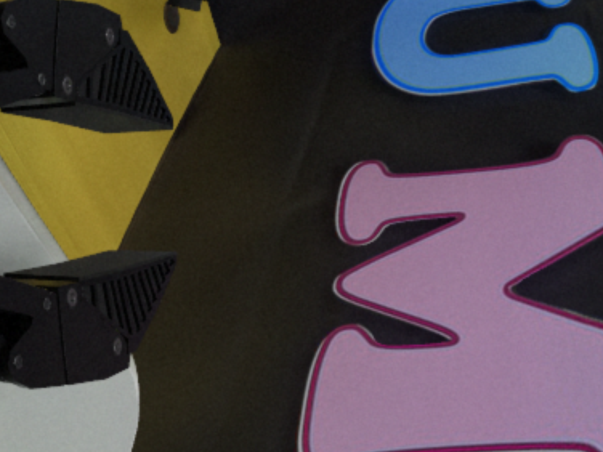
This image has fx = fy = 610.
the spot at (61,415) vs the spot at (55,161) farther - the spot at (55,161)
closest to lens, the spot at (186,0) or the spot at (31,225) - the spot at (31,225)
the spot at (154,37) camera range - 0.918 meters
